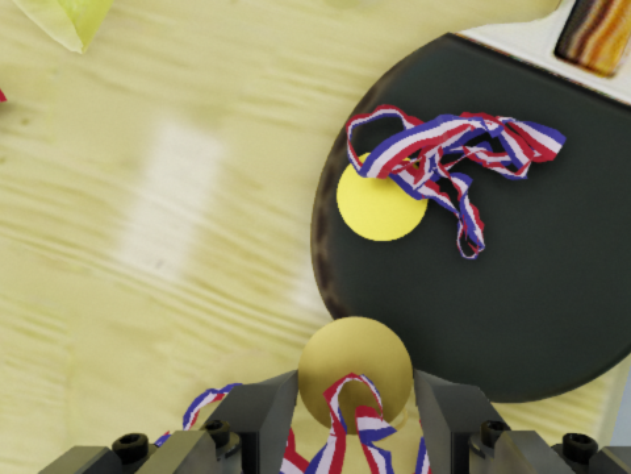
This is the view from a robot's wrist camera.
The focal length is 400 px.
**Question:** Estimate the camera's range to pixel [484, 244]. Use inches. Answer in JSON.
**Answer:** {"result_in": 6.5}

**Question:** I'm wondering how far the gold medal at [383, 358] is from pixel [314, 223]. Use inches. Answer in JSON.
**Answer:** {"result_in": 2.7}

**Question:** How far is it from pixel [539, 316] over to pixel [564, 261] (inches)? Answer in JSON.
**Answer:** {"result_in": 1.0}

**Question:** What distance separates the gold medal at [383, 358] from the camera (inches)? Answer in JSON.
**Answer:** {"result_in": 5.3}

**Question:** Please report the distance between the lens and pixel [539, 316]. Use inches. Answer in JSON.
**Answer:** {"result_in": 6.3}

**Question:** Which is farther away in this picture, pixel [217, 470] or pixel [425, 227]? Answer in JSON.
**Answer:** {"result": "pixel [425, 227]"}

**Question:** Need depth of pixel [564, 261] from the camera. Use inches. Answer in JSON.
**Answer:** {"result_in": 6.3}

**Question:** Guess how far pixel [331, 244] is from the lens. Use inches. Answer in JSON.
**Answer:** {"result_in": 6.9}

